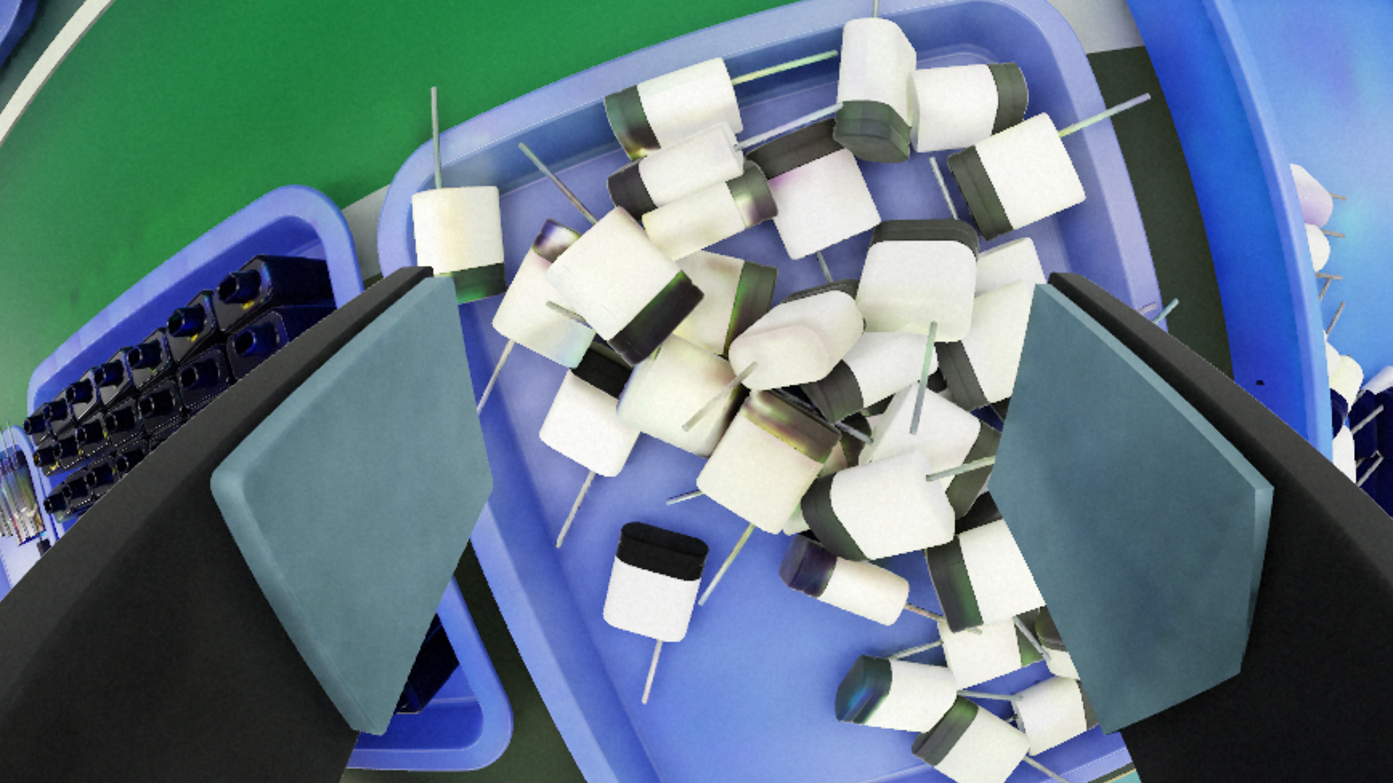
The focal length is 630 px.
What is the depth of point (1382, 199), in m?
0.231
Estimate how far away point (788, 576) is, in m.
0.250
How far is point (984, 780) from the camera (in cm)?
25.3
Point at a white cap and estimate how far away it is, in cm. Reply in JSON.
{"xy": [652, 567], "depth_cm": 26.4}
